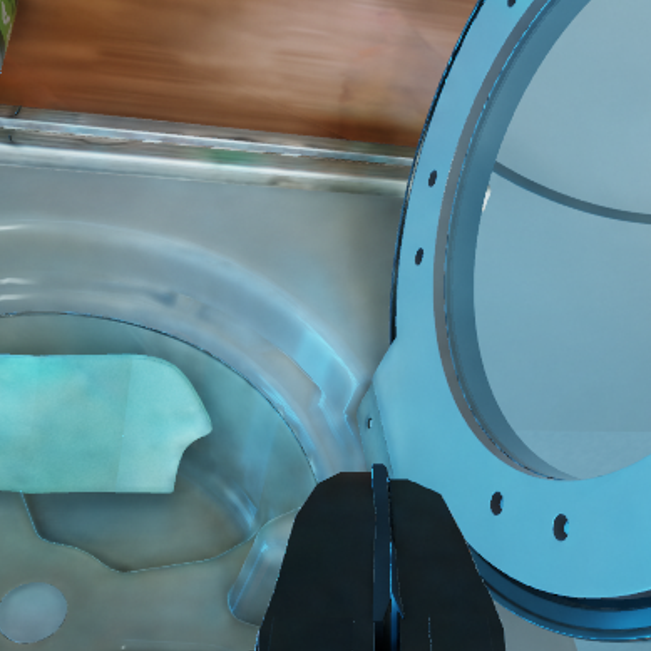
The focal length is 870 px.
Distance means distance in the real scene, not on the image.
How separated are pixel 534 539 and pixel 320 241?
222mm

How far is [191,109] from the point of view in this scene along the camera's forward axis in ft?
1.524

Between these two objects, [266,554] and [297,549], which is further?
[266,554]

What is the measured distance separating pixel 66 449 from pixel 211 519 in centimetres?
8.7

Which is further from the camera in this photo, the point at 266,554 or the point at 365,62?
the point at 365,62

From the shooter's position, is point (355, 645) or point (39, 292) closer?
point (355, 645)

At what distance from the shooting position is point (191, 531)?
0.451 meters

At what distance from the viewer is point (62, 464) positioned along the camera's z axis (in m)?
0.418

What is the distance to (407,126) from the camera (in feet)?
1.601

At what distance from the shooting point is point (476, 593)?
0.127 m

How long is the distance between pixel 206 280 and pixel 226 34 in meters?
0.128

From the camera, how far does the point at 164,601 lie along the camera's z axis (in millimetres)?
406

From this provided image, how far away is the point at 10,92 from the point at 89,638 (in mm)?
267

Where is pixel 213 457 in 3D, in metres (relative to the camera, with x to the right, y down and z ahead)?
(-0.059, 0.070, 0.464)

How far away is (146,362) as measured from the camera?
1.371 ft

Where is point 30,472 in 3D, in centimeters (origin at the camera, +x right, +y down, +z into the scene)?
(-13.6, 6.8, 41.3)

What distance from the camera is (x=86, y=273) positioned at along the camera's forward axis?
1.382 feet

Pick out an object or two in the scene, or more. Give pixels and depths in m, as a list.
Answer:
- light turquoise folded cloth [136, 437]: 0.428 m
